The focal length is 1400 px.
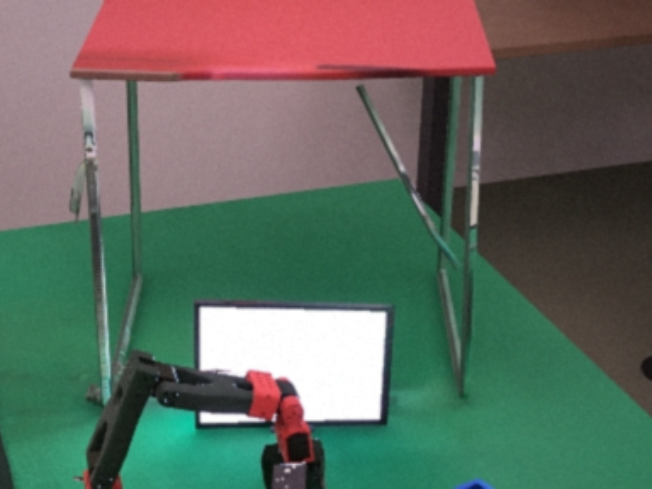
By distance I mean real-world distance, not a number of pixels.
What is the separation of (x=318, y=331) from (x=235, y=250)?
535 mm

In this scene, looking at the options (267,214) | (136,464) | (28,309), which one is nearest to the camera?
(136,464)

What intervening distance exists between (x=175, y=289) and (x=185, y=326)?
115 millimetres

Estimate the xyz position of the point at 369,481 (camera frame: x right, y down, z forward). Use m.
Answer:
(0.052, 0.287, 1.697)

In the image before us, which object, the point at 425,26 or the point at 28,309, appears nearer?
the point at 425,26

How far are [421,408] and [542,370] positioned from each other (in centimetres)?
20.1

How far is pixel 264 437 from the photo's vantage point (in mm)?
1775

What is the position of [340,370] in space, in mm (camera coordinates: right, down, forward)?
(18, 159, 1760)

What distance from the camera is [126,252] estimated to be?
2224 millimetres

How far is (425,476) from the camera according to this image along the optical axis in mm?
1710

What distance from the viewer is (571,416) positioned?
6.026ft

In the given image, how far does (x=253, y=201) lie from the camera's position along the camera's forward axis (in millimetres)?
2411

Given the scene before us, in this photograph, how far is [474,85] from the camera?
5.542ft

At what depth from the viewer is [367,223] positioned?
2346mm

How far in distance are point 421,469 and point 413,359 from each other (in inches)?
10.30

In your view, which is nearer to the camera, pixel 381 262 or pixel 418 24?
pixel 418 24

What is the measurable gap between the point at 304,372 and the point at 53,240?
2.185 ft

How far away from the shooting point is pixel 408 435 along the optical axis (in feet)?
5.863

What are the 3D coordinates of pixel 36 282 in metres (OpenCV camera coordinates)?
(-0.437, 0.058, 2.124)

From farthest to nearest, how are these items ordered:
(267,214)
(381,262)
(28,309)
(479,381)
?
(267,214)
(381,262)
(28,309)
(479,381)

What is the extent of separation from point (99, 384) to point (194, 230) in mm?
485

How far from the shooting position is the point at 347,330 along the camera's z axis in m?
1.735

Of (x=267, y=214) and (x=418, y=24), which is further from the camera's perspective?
(x=267, y=214)
